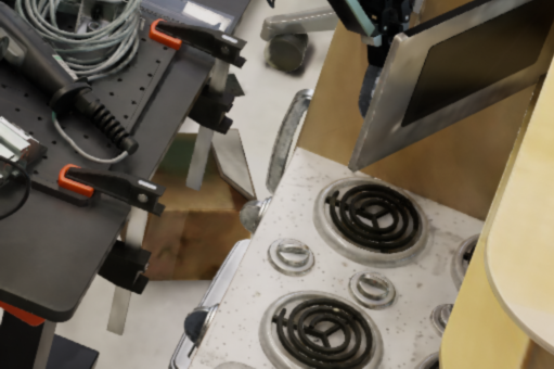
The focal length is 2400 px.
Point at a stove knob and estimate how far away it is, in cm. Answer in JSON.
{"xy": [295, 255], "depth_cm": 260.4}
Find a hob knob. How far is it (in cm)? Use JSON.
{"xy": [371, 288], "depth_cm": 259.8}
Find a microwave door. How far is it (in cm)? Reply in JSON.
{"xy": [502, 41], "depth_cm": 244.1}
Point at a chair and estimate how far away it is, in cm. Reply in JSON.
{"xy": [274, 30], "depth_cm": 370.7}
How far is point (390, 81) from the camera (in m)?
2.32
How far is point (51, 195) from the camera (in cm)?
238.3
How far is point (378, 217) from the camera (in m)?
2.69
